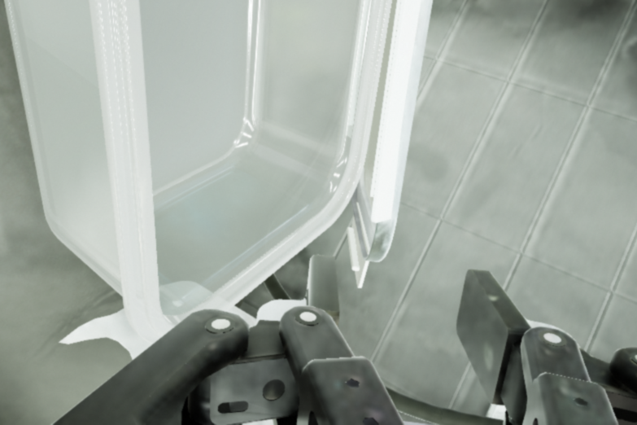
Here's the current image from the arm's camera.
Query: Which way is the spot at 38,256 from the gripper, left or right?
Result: Left.
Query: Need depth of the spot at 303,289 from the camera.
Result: Approximately 0.338 metres.
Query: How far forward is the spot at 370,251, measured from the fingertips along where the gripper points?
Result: Approximately 0.038 metres.
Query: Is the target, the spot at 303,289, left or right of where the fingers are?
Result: Left.
